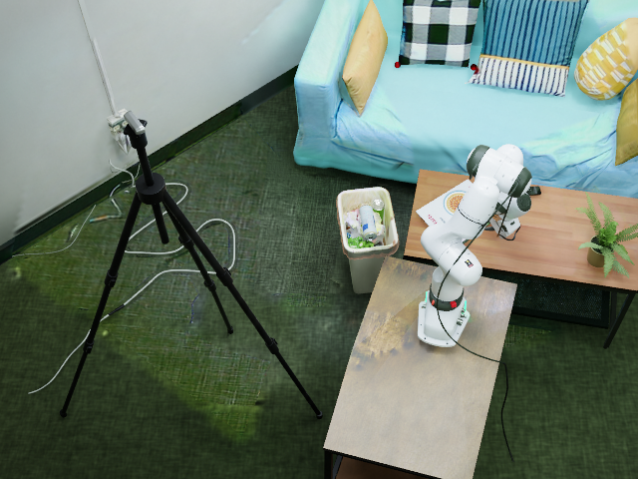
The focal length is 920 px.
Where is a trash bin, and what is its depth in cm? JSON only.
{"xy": [369, 270], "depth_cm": 394.3}
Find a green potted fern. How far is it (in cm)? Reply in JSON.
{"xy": [601, 245], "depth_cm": 351.8}
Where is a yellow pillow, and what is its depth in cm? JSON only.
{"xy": [361, 68], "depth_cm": 407.3}
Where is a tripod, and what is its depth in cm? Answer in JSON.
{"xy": [151, 191], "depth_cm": 277.4}
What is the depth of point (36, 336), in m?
4.048
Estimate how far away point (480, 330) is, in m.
3.325
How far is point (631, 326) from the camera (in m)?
3.941
